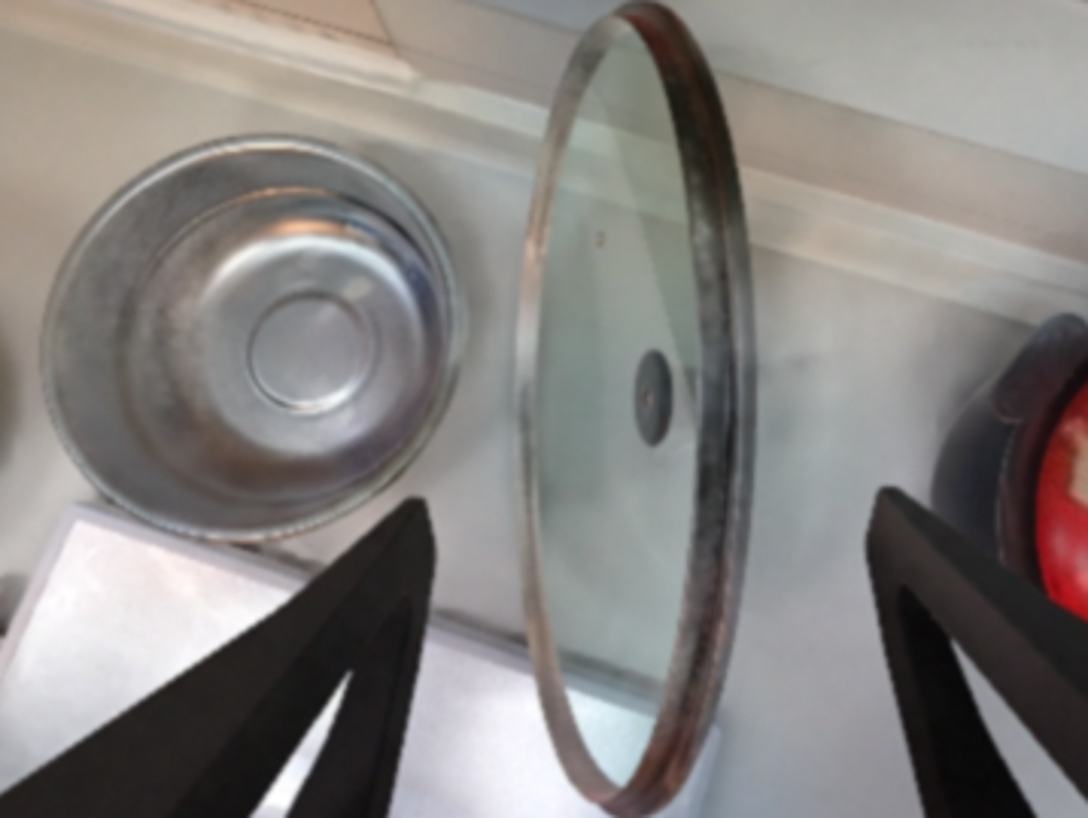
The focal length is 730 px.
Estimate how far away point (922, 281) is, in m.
0.486
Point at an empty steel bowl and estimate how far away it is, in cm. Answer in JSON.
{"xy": [177, 393], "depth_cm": 45.6}
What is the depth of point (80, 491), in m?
0.451
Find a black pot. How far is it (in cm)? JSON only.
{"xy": [980, 506], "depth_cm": 38.1}
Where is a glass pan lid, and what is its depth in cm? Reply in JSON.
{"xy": [627, 147], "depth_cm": 32.7}
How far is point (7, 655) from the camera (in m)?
0.414
